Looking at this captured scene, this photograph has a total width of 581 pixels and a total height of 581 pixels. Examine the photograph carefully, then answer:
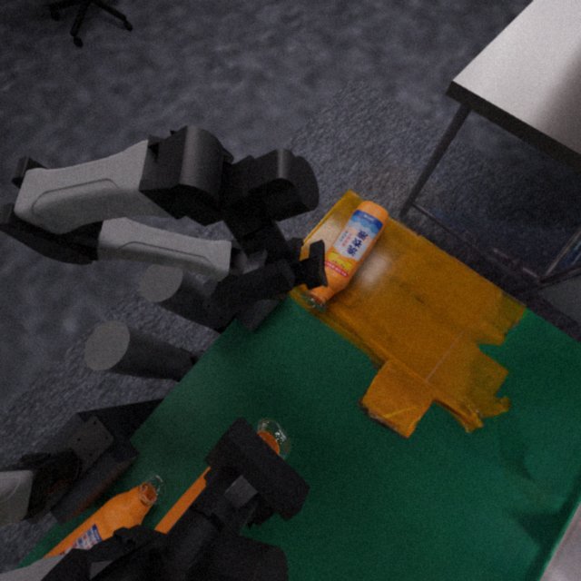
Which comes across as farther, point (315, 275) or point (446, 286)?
point (446, 286)

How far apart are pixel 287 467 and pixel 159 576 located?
0.122 metres

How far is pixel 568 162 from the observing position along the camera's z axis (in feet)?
2.671

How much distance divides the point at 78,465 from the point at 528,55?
1566mm

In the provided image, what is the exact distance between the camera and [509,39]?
90.4cm

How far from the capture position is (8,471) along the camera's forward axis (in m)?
0.443

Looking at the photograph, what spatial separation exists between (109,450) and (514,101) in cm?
134.5

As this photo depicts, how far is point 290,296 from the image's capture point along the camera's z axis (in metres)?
0.735

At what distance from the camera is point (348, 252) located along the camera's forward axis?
2.239ft

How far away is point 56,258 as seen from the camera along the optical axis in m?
0.424

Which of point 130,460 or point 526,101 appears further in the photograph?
point 526,101

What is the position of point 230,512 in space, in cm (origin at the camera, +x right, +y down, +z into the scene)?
(-5.9, 21.8, 28.9)

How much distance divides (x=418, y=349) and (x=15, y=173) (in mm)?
758

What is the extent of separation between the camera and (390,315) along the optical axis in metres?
0.707

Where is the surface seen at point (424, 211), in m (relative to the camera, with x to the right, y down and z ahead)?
(0.654, -0.388, 1.434)

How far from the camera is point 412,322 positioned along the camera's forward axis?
0.699 metres

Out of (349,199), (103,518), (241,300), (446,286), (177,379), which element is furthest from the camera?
(177,379)
